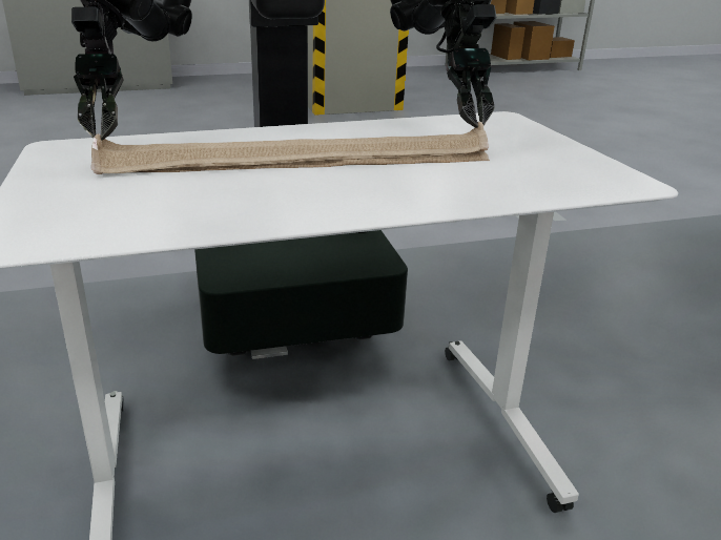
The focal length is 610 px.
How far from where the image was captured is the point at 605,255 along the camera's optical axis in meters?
2.636

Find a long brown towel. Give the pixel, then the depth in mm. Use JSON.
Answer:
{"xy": [455, 146], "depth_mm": 1256}

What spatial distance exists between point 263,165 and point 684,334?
165.4cm

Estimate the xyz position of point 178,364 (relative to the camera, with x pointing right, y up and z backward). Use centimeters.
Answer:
(-56.6, -28.8, -188.5)

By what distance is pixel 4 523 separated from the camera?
1373 mm

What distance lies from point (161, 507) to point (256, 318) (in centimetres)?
52.4

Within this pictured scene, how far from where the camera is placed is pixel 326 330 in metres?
1.789

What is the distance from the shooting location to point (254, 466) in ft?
5.114

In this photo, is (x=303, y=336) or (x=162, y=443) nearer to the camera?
(x=162, y=443)

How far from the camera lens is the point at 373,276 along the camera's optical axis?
175.1 centimetres

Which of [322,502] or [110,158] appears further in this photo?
[322,502]

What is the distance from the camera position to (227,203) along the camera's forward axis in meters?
1.028

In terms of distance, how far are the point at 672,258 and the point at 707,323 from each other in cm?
47.5

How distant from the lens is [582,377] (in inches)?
76.14

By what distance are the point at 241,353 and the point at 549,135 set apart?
1.068 m

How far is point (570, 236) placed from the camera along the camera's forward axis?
2.780 metres

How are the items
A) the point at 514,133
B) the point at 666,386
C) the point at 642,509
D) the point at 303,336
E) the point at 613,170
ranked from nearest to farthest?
the point at 613,170, the point at 514,133, the point at 642,509, the point at 303,336, the point at 666,386

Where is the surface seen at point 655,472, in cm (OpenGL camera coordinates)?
(72.6, -49.6, -162.8)
